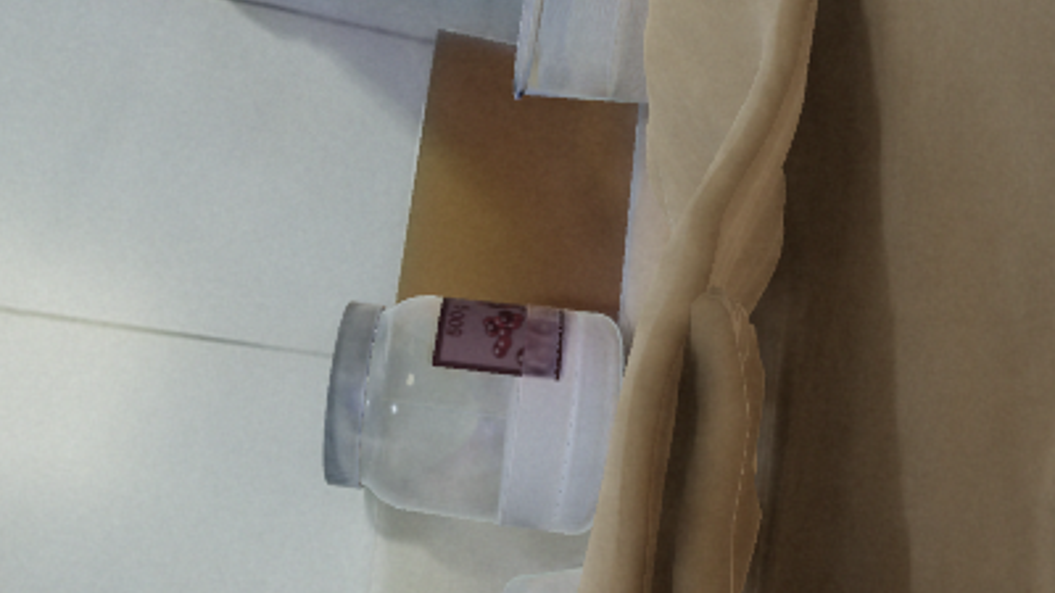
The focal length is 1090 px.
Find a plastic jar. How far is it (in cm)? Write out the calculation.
Position in the image: (439, 372)
Edge pixels: (475, 518), (505, 303)
Apparent size = √((505 − 475)² + (518 − 303)²) = 217 px
Physical size ≈ 13.2 cm
Depth = focal length × physical size / apparent size = 1090 × 13.2 / 217 = 66.3 cm
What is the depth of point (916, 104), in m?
0.160
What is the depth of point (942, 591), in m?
0.123
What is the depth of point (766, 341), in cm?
33.2
